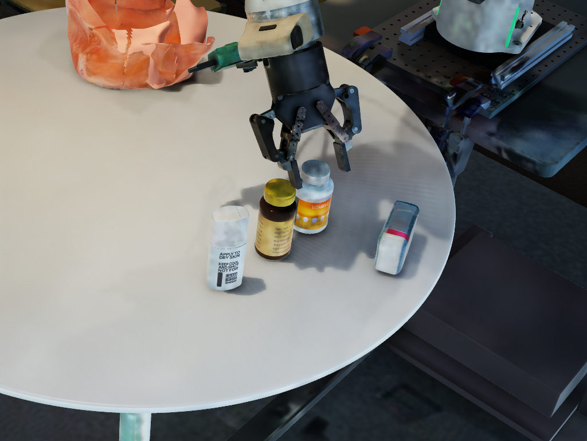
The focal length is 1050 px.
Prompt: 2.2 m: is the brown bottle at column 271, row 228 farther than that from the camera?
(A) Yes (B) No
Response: (B) No

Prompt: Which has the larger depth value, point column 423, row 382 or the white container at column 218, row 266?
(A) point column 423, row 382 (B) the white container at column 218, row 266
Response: (A) point column 423, row 382

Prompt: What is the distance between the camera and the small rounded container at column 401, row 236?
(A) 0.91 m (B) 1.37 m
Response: (B) 1.37 m

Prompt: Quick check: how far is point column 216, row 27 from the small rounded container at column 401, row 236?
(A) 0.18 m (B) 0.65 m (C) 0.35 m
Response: (B) 0.65 m

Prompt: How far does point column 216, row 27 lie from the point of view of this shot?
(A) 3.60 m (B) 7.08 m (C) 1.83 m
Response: (C) 1.83 m

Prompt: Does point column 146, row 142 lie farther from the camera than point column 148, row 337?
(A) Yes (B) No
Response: (A) Yes

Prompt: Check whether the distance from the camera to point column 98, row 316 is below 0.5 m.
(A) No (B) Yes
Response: (A) No

